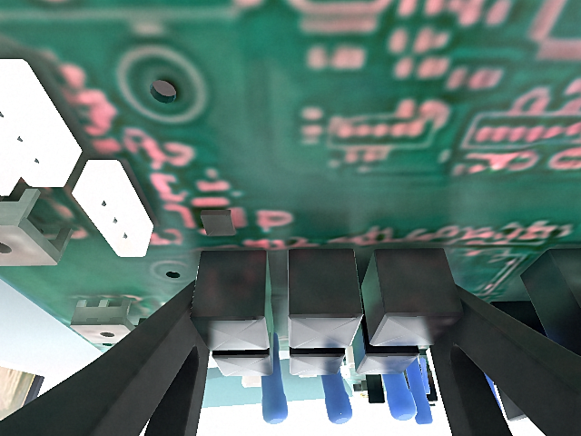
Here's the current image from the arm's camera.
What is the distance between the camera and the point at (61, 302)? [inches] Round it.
Approximately 4 in
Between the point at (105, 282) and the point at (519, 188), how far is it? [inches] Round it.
Approximately 4 in
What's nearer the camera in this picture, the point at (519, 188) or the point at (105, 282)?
The point at (519, 188)
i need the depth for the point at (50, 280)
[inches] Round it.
Approximately 3 in
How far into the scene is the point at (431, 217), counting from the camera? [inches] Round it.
Approximately 3 in
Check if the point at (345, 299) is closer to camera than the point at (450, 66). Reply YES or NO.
NO
